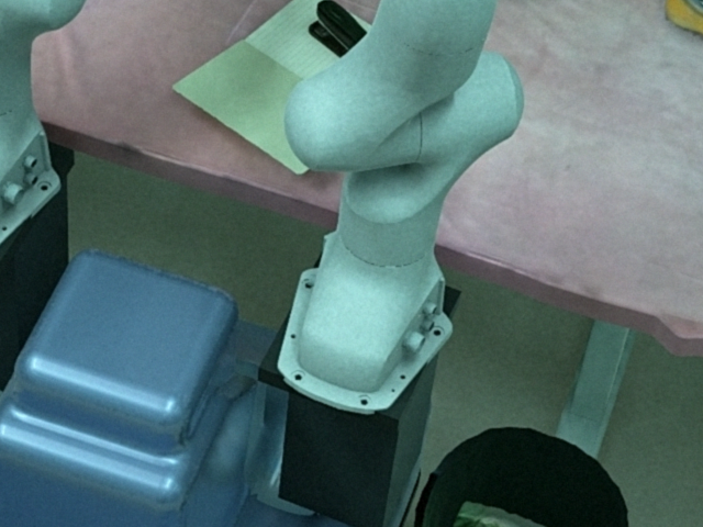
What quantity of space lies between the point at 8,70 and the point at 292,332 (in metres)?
0.43

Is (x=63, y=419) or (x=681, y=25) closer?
(x=63, y=419)

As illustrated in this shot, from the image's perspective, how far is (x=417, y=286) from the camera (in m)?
2.57

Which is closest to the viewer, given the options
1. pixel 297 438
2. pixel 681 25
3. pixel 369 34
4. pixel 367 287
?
pixel 369 34

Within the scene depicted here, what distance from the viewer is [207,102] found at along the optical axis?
2.82m

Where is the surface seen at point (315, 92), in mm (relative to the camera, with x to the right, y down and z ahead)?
(-36, -174, 2351)

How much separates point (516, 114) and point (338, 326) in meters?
0.33

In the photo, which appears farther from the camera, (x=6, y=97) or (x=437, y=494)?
(x=437, y=494)

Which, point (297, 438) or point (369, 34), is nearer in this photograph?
point (369, 34)

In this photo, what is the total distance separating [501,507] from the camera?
10.699ft

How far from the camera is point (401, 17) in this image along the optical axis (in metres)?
2.20

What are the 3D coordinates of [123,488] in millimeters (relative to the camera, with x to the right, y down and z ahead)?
(-254, 251, 2578)

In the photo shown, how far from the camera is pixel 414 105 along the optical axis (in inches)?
90.50

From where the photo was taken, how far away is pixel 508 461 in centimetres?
318.9

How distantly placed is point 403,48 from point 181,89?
0.66m

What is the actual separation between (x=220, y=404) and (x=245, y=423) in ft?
0.53

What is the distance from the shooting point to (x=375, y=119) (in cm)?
232.2

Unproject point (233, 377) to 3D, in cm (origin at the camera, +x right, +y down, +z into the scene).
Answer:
(-14.0, 13.5, 274.5)

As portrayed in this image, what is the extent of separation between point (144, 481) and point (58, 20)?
1.708 feet

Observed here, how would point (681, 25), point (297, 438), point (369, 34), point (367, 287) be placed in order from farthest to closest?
1. point (681, 25)
2. point (297, 438)
3. point (367, 287)
4. point (369, 34)

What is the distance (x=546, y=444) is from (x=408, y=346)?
62.6 centimetres

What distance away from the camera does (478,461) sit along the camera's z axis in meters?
3.17

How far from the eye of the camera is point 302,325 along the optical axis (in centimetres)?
263.4
